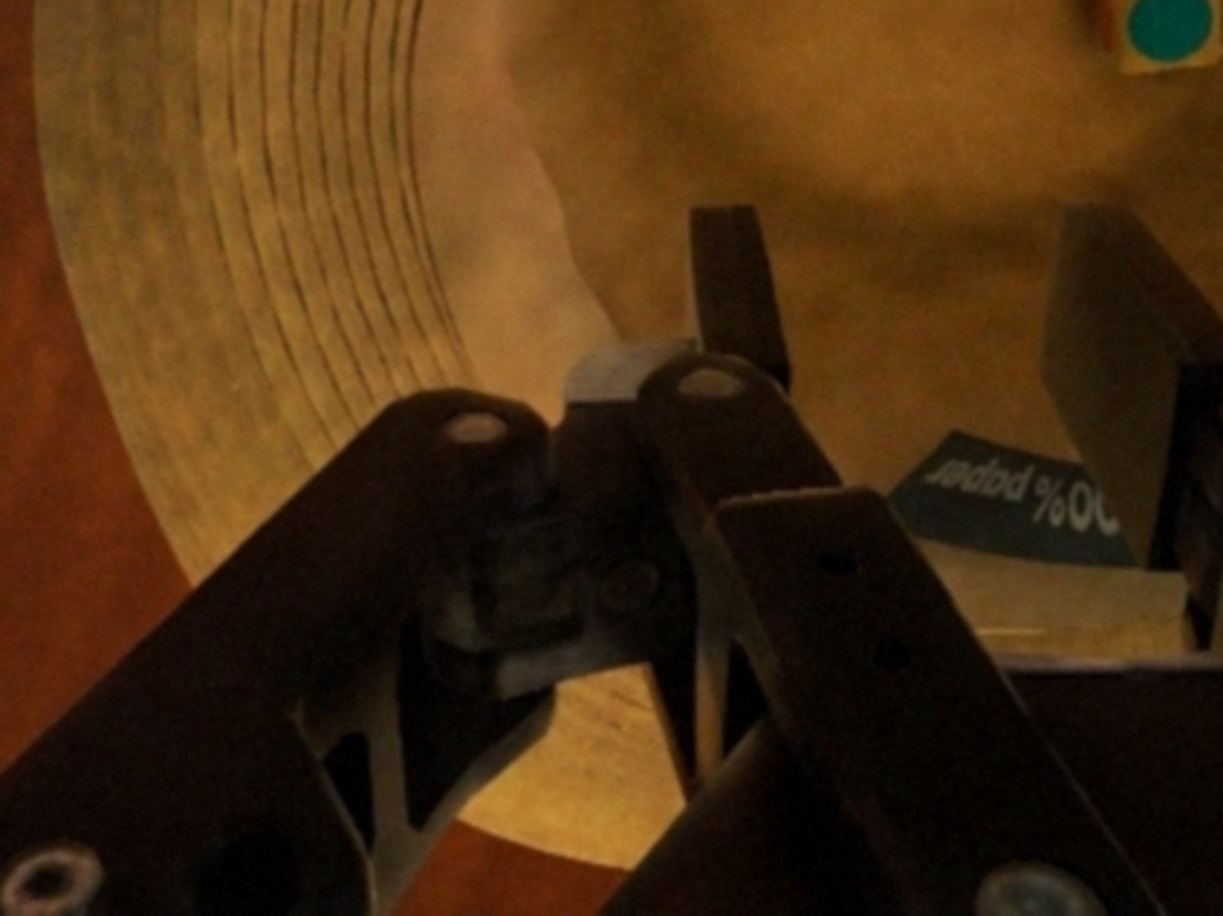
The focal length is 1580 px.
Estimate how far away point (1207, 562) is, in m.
0.130
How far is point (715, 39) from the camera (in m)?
0.330
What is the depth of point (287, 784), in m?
0.085
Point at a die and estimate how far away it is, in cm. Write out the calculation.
Location: (1181, 21)
Endpoints: (1096, 15), (1219, 0)
Span in the image = √((1219 − 1096)² + (15 − 0)²) = 124 px
Real span ≈ 2.4 cm
Distance from the camera = focal length × real span ÷ span in the image = 1580 × 2.4 ÷ 124 = 30.6 cm
